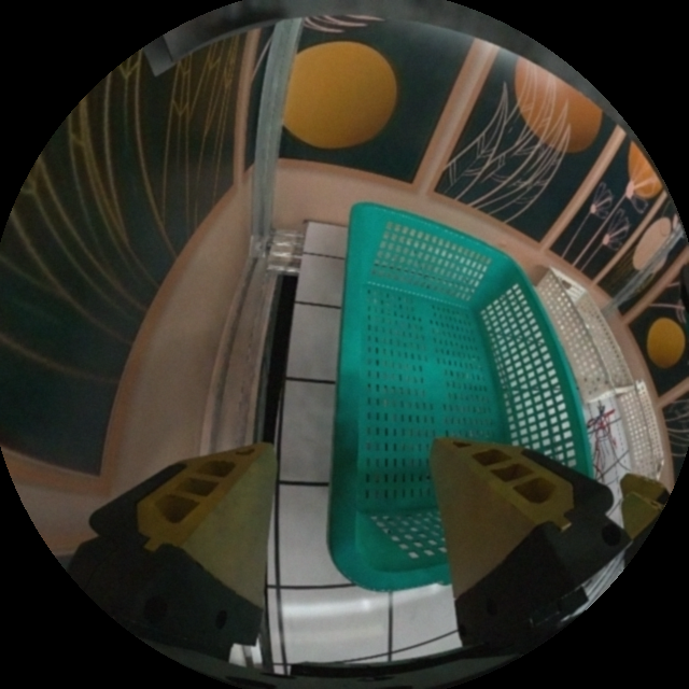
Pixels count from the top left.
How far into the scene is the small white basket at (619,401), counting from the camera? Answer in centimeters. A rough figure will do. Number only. 37
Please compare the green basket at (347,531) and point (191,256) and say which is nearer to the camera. green basket at (347,531)
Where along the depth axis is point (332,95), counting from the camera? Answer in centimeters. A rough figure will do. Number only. 22
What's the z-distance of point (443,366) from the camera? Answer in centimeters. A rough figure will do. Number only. 29
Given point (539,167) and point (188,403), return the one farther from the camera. point (539,167)
